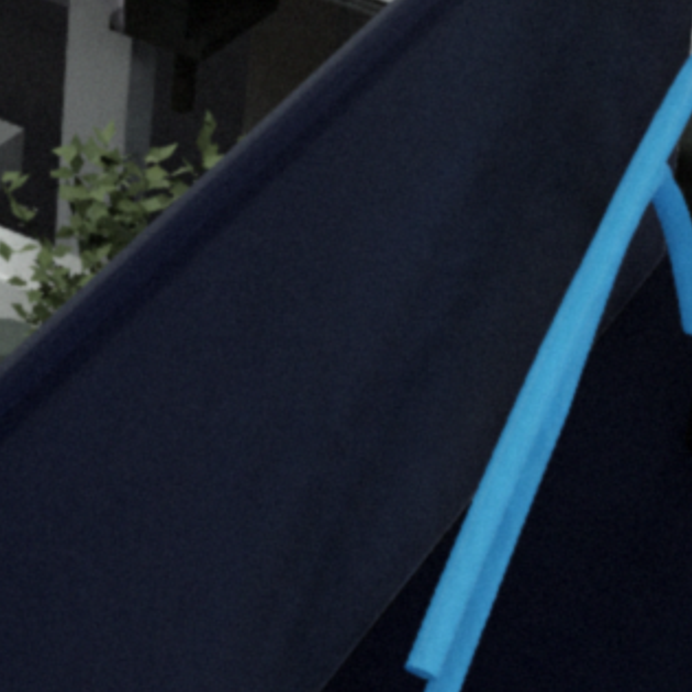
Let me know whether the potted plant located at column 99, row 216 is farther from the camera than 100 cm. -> no
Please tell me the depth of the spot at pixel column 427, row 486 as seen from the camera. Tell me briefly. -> 58.5 cm, roughly.
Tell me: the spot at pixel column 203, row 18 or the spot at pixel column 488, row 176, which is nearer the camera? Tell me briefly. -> That would be the spot at pixel column 488, row 176.
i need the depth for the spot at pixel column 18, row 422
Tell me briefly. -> Maybe 42.0 cm.
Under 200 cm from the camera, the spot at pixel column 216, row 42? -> yes
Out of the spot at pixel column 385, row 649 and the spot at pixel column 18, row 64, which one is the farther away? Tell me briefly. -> The spot at pixel column 18, row 64, it's more distant.
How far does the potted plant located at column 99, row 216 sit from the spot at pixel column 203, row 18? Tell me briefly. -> They're about 53.4 cm apart.
